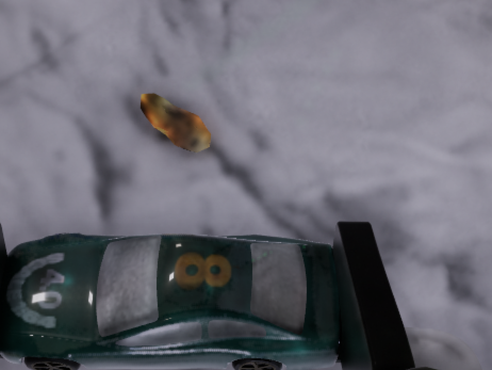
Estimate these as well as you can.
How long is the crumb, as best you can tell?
2.1 cm
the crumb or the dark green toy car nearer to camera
the dark green toy car
